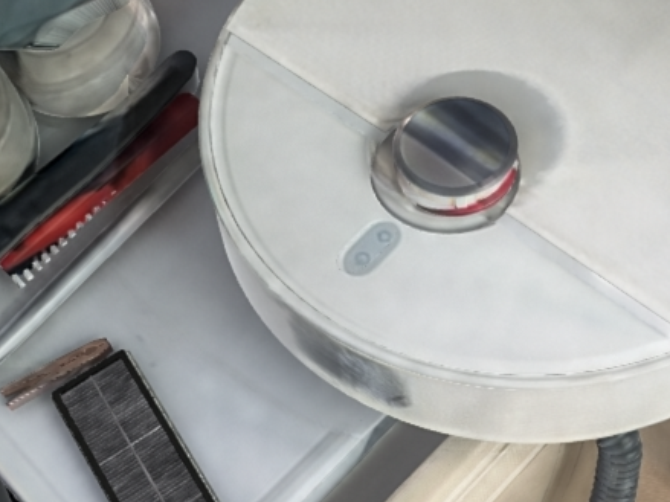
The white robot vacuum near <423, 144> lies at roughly 69.5 cm from the camera.
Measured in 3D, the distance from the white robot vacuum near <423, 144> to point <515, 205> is 5.5 cm.
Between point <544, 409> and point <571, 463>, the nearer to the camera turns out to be point <544, 409>.
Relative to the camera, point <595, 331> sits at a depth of 65.0 cm.
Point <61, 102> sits 85.9 cm from the camera.
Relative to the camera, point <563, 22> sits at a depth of 75.3 cm.
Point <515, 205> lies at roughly 69.2 cm from the camera.
